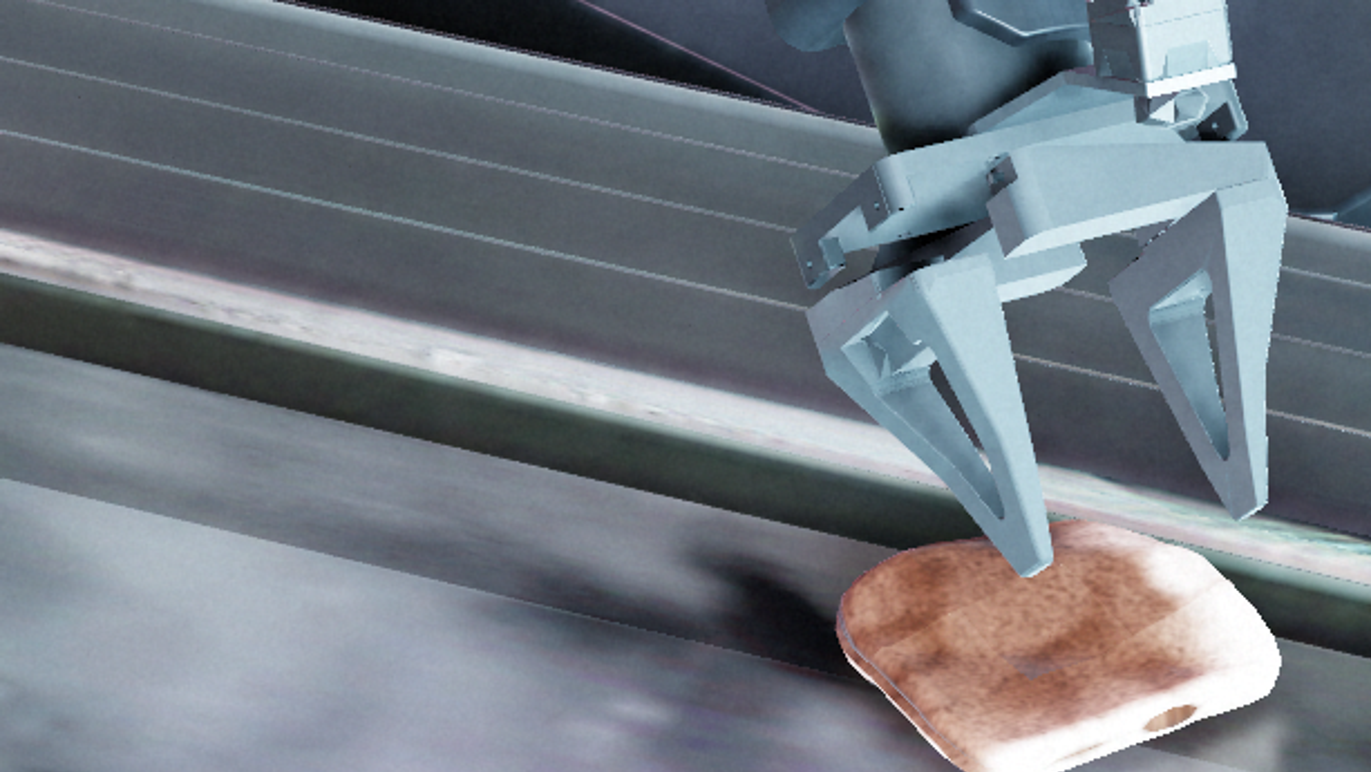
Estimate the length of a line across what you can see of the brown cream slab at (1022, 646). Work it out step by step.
Physical size ~ 8.9 cm
Edge pixels: (887, 695), (1220, 575)
Size in pixels = sqrt((1220 - 887)**2 + (695 - 575)**2) = 354 px
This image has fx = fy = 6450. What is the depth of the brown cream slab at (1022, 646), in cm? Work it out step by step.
Distance from the camera = focal length * physical size / size in pixels = 6450 * 8.9 / 354 = 162.2 cm
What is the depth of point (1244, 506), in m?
1.605
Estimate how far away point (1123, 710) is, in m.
1.558
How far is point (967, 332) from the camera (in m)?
1.552
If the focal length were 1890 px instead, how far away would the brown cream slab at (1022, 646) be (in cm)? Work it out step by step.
Distance from the camera = focal length * physical size / size in pixels = 1890 * 8.9 / 354 = 47.5 cm
